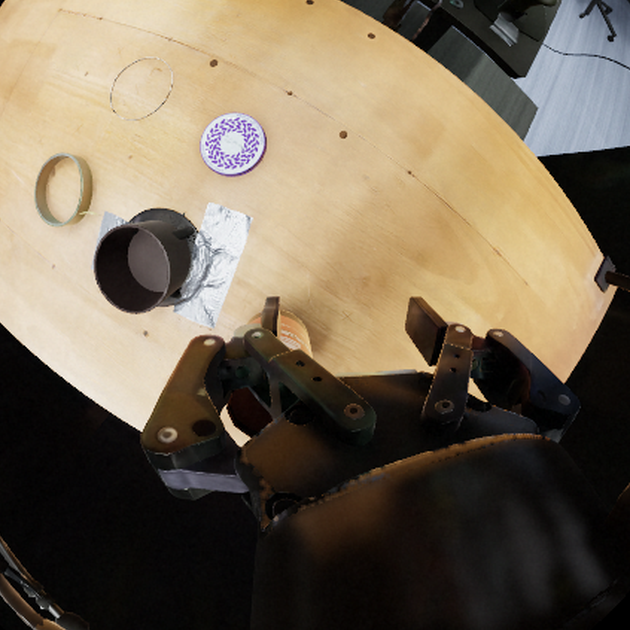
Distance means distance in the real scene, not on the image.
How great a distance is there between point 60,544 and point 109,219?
497 mm

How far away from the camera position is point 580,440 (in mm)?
351

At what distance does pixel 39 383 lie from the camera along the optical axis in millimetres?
505

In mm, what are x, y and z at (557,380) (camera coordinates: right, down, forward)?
(92, 26, 89)

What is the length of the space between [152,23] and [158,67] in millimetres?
72

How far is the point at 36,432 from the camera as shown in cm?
42.0

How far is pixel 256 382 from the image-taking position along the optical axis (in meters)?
0.12

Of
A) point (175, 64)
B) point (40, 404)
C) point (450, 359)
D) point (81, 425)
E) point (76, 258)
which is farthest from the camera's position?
point (81, 425)

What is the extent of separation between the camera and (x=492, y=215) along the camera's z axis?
0.30 m

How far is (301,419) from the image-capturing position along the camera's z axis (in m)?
0.09

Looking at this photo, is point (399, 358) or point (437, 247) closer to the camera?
point (437, 247)

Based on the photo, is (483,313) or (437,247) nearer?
(437,247)

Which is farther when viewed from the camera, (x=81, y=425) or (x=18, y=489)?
(x=81, y=425)

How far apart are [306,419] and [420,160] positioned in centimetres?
29.5

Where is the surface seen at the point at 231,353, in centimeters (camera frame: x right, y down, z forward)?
(-3.2, 1.5, 11.4)

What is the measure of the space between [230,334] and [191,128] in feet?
0.73

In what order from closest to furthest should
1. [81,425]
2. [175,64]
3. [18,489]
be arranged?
1. [175,64]
2. [18,489]
3. [81,425]

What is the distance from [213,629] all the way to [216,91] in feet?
2.54

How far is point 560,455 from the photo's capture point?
0.04 meters

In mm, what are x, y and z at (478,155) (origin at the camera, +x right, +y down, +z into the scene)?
(189, -176, 282)

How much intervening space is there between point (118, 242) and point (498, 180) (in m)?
0.42

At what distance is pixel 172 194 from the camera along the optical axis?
0.27 metres

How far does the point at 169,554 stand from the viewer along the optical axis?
1.338 ft
